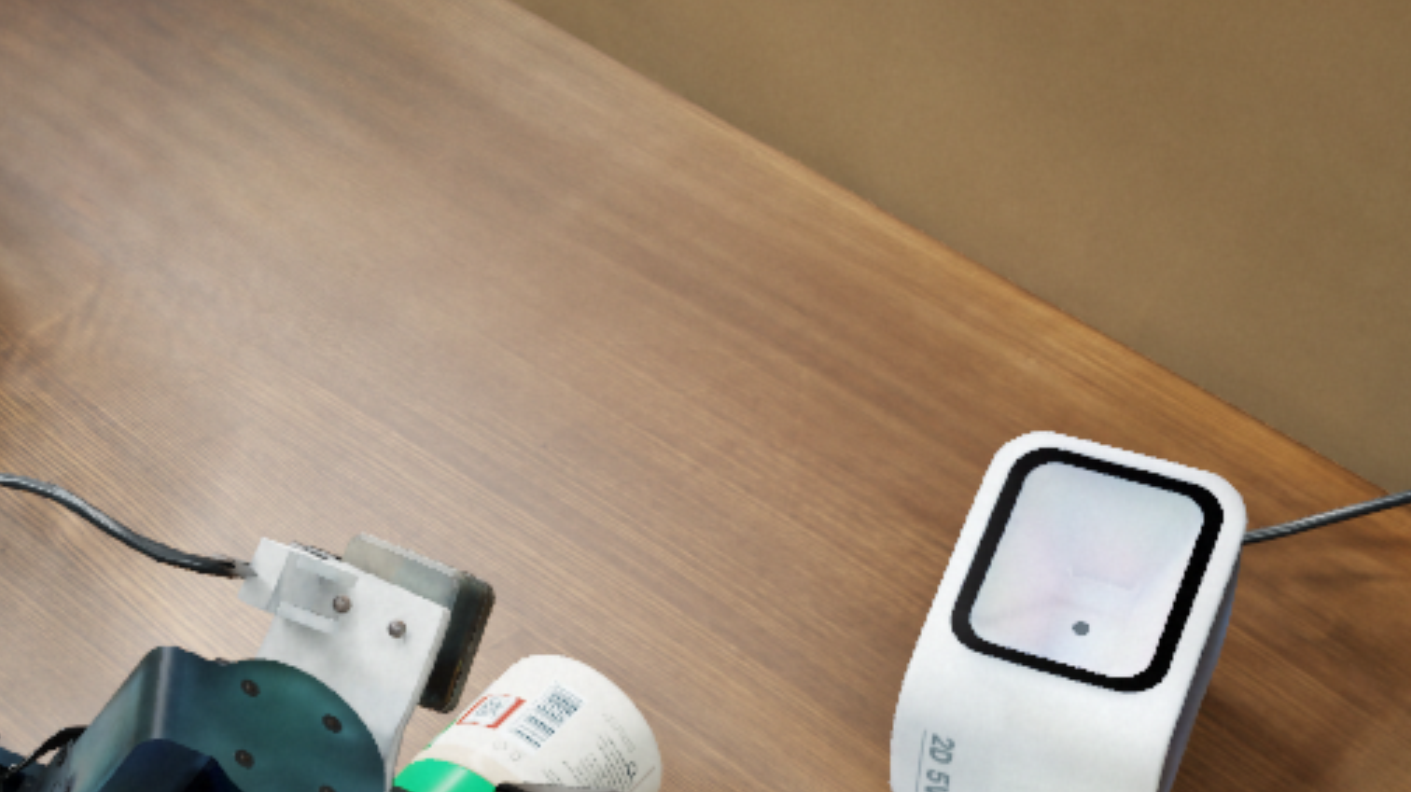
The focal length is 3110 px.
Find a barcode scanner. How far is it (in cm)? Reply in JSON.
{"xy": [1059, 530], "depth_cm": 106.1}
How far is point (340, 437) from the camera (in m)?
1.221
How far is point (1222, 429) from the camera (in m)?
1.195
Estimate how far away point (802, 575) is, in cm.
114.5
